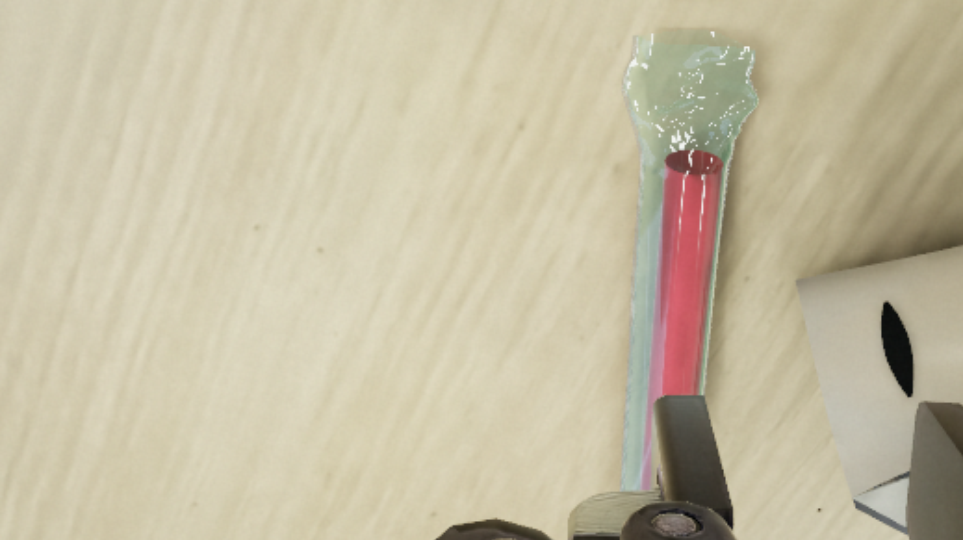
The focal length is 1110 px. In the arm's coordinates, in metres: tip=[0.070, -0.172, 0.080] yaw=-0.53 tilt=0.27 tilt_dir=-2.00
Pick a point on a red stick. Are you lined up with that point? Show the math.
Red stick: pixel (707, 73)
Spot straight below the gripper: (737, 205)
Offset right in the image ≈ -0.009 m
Offset up in the image ≈ 0.033 m
Image right, in the arm's axes = (cos(yaw), sin(yaw)) = (cos(-0.53), sin(-0.53)) = (0.863, -0.506)
Image up, in the arm's axes = (-sin(yaw), cos(yaw)) = (0.506, 0.863)
Move = offset right × image right + offset up × image up = -0.009 × (0.863, -0.506) + 0.033 × (0.506, 0.863) = (0.009, 0.033) m
New position = tip + move = (0.070, -0.172) + (0.009, 0.033) = (0.079, -0.139) m
Length of the move = √(0.009² + 0.033²) = 0.034 m
Lined up (within 0.02 m)? 0.034 ≥ 0.02, so no
